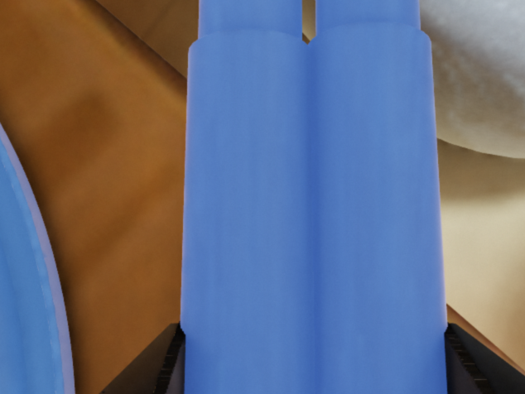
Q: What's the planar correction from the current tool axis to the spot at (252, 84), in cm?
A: Shift 0.9cm left and 4.0cm up.
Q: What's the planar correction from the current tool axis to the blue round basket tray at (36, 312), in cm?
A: You'd move 6.6cm left and 3.0cm down.
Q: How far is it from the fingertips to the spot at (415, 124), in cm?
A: Looks like 3.8cm.
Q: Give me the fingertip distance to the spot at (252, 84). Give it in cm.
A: 4.1cm in a straight line.
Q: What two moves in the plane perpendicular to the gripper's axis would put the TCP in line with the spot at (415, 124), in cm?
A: The gripper should go 1.6cm right and 3.4cm up.
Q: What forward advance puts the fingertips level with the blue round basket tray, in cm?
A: 6.1cm more.
